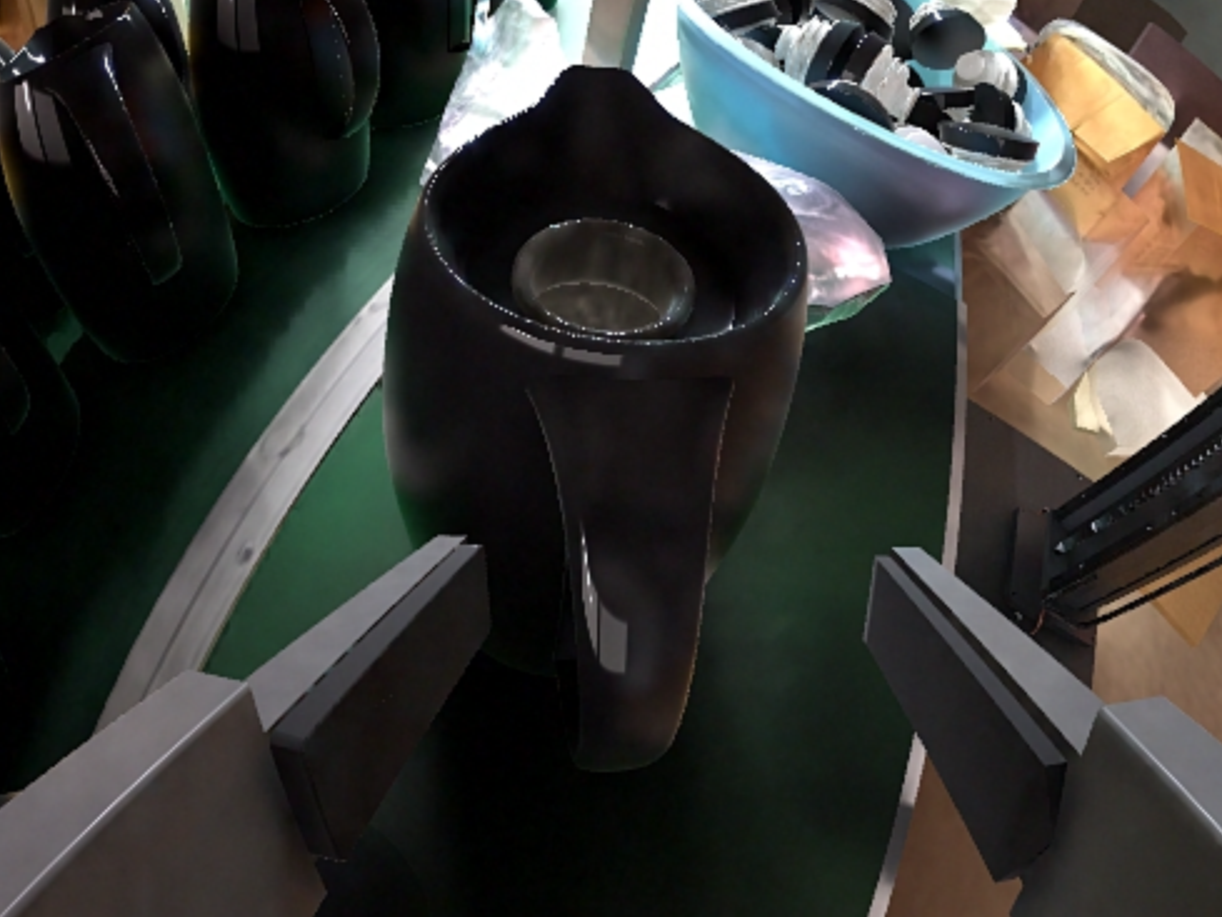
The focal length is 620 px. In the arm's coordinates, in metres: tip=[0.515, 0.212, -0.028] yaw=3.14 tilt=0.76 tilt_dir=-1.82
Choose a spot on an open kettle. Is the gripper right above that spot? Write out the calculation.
Open kettle: pixel (553, 433)
Where the gripper would land: (641, 642)
Offset right in the picture ≈ -0.019 m
Offset up in the picture ≈ 0.028 m
Picture right, in the arm's axes = (cos(yaw), sin(yaw)) = (cos(3.14), sin(3.14)) = (-1.000, 0.002)
Picture up, in the arm's axes = (-sin(yaw), cos(yaw)) = (-0.002, -1.000)
Move = offset right × picture right + offset up × picture up = -0.019 × (-1.000, 0.002) + 0.028 × (-0.002, -1.000) = (0.019, -0.028) m
Goal = tip + move = (0.515, 0.212) + (0.019, -0.028) = (0.534, 0.184) m
Length of the move = √(0.019² + (-0.028)²) = 0.034 m
Lined up (within 0.02 m)? 0.034 ≥ 0.02, so no
